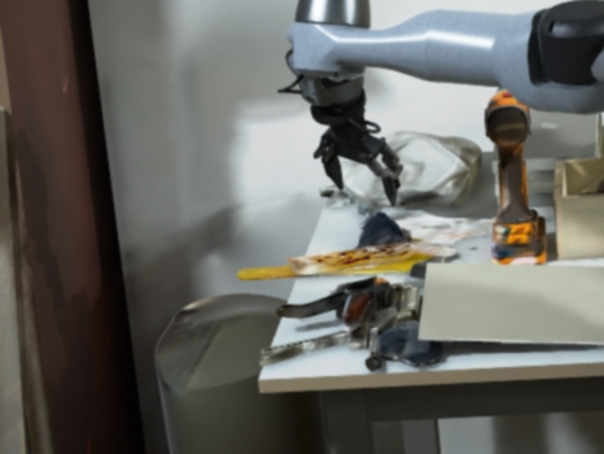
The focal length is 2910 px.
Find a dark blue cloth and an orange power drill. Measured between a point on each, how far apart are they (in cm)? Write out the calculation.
Dark blue cloth: pixel (424, 353), depth ≈ 364.0 cm
Orange power drill: pixel (521, 241), depth ≈ 394.6 cm
Gap in the image plane ≈ 18.9 cm
Depth gap = 394.6 - 364.0 = 30.6 cm
Distance = √(gap in the image plane² + depth gap²) = √(18.9² + 30.6²) = 36.0 cm
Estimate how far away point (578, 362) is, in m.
3.601
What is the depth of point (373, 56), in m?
3.475
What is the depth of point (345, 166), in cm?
440.8
